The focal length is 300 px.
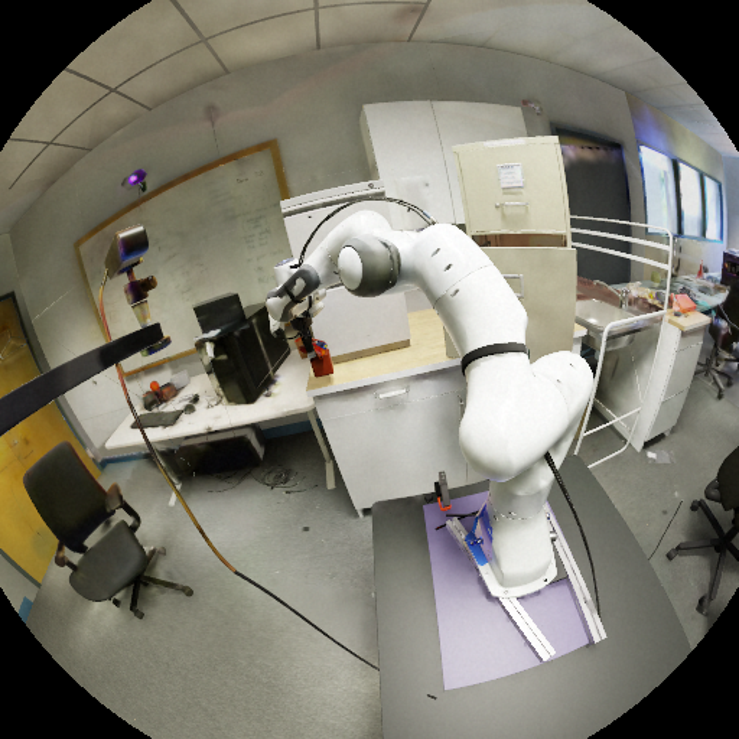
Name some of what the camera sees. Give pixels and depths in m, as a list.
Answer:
- drawer (413,384): 1.126 m
- dark box (228,318): 1.272 m
- office chair (62,478): 0.831 m

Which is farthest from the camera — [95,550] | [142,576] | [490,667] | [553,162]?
[142,576]

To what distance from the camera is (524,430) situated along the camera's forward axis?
0.284 meters

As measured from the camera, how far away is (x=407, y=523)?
2.100 feet

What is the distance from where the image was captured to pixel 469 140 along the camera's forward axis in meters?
1.246

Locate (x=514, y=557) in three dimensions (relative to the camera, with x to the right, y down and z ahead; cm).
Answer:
(24.9, 32.4, 39.3)

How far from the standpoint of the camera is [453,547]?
54.2 cm

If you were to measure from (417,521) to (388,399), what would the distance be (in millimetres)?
568

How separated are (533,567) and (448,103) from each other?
198.5 centimetres

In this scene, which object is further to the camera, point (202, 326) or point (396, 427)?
point (202, 326)

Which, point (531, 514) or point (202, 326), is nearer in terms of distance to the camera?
point (531, 514)

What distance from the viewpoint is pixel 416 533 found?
0.609 metres

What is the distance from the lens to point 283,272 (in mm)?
786

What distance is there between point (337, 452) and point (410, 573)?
77.6cm

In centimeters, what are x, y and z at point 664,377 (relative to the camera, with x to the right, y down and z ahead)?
(166.4, 4.5, 106.9)

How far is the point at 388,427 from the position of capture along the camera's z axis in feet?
3.987

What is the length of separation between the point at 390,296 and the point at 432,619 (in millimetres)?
1030

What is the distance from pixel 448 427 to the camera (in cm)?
124.5
